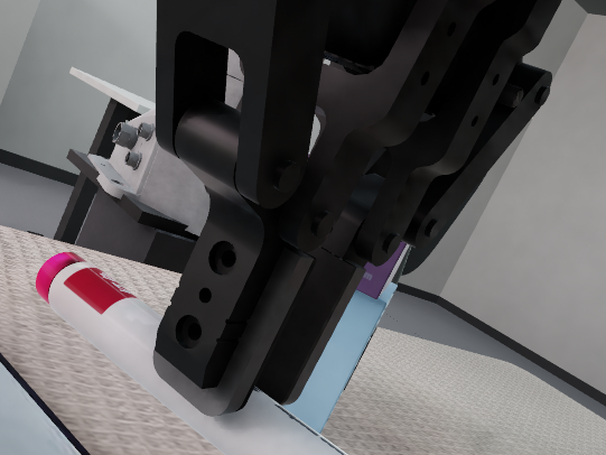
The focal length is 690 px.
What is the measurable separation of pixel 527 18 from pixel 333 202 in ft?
0.168

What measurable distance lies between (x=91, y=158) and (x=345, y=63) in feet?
2.063

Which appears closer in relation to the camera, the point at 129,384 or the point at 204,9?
the point at 204,9

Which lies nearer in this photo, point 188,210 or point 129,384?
point 129,384

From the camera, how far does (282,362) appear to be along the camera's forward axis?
15.3cm

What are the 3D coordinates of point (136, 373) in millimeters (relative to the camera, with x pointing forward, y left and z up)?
(152, 38, -33)

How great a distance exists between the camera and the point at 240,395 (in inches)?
5.31

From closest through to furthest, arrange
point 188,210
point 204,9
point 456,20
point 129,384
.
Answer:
point 204,9, point 456,20, point 129,384, point 188,210

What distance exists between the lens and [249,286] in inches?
5.00

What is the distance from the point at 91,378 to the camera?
10.22 inches

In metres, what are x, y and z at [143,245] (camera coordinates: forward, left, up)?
(0.594, 0.139, -0.016)

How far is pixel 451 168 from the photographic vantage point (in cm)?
15.1

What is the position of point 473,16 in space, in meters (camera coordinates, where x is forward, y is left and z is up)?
(0.125, -0.029, 0.036)

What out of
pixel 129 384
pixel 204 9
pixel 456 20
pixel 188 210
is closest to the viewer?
pixel 204 9

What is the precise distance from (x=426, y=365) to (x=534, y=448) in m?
0.110

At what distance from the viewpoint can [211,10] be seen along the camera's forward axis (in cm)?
9.9

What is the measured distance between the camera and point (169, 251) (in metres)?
0.599

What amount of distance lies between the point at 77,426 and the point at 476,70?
0.166m

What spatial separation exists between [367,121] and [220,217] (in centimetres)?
3.3

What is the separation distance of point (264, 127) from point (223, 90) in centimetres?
2.3

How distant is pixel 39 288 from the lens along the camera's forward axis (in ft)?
0.565

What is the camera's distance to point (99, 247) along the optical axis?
0.655 metres
